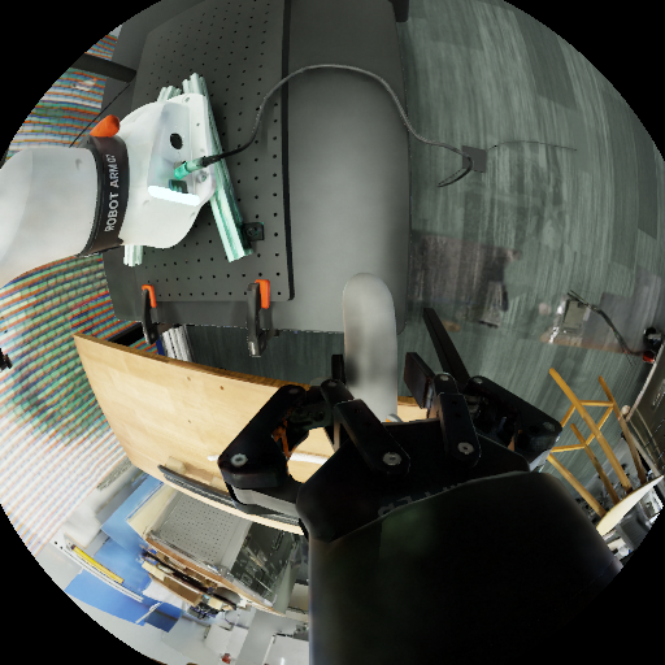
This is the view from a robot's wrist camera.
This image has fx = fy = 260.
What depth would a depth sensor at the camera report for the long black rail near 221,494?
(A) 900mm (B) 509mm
(B) 509mm
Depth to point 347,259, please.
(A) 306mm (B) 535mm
(A) 306mm
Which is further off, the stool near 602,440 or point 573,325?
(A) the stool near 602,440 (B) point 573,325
(B) point 573,325
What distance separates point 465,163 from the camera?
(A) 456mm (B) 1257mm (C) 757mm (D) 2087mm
(C) 757mm
